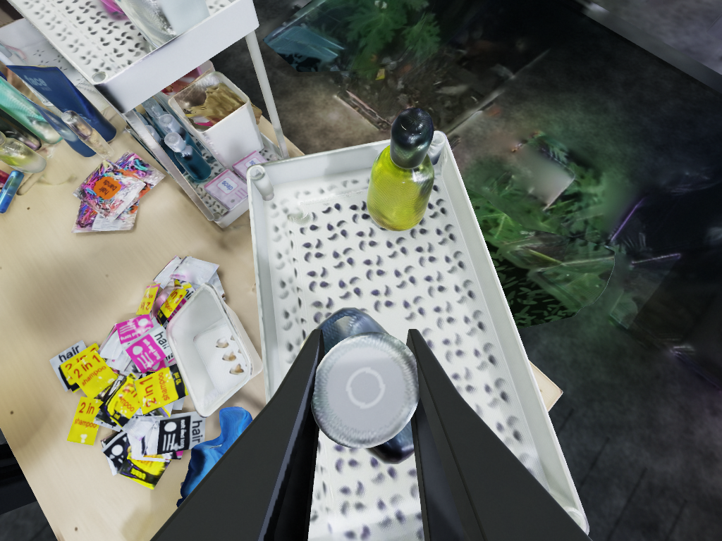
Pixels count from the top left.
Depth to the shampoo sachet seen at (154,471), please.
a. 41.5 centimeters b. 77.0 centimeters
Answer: a
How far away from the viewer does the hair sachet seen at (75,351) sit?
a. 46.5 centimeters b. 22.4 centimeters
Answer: a
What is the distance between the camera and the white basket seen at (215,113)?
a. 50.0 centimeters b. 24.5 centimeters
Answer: a
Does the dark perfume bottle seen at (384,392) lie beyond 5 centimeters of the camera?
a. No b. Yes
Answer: b
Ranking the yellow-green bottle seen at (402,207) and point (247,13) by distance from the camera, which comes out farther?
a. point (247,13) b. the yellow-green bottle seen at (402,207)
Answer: a
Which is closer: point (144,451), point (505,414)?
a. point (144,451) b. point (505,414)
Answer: b
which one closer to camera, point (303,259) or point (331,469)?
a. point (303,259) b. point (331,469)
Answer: b
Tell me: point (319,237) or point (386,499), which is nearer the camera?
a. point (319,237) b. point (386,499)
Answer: b
